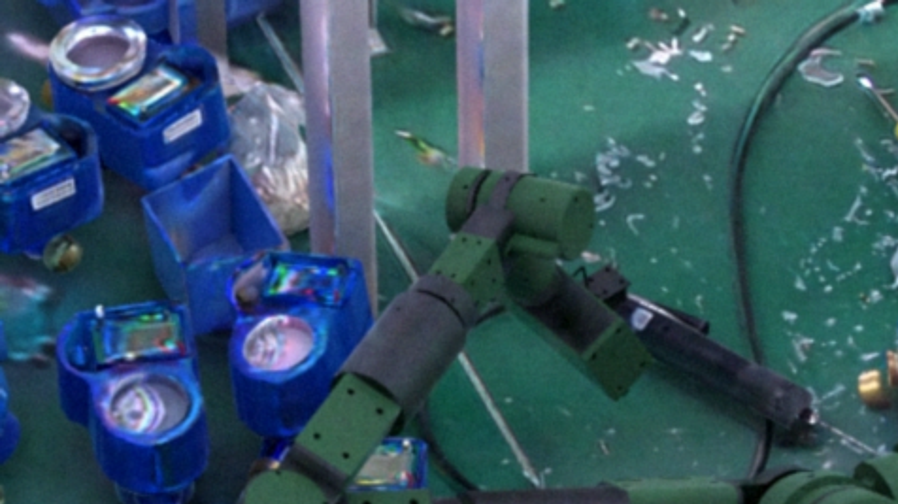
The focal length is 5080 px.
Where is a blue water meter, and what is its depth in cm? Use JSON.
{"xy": [149, 369], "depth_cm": 382.1}
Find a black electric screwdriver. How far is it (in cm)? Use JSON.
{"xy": [787, 399], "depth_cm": 391.1}
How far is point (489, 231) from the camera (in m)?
3.568
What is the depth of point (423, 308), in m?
3.503
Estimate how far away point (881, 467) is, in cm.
354.4
